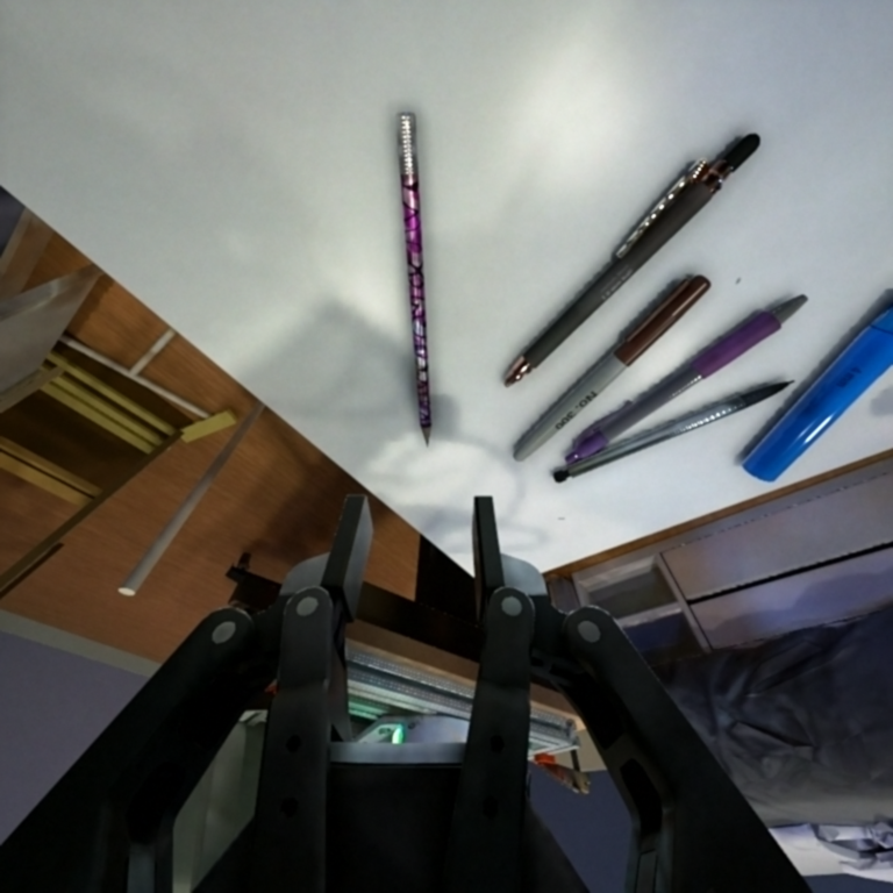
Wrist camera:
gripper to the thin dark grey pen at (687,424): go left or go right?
right
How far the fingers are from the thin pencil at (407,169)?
14 centimeters
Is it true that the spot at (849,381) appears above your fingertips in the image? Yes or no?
yes
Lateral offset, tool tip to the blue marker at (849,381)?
23 centimeters right
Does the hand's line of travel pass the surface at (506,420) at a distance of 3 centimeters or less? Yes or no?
no
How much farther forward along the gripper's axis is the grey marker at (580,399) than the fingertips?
9 centimeters
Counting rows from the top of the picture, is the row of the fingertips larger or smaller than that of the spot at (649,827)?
smaller
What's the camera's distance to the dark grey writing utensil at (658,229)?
16 centimeters
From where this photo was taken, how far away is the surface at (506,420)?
23 centimeters
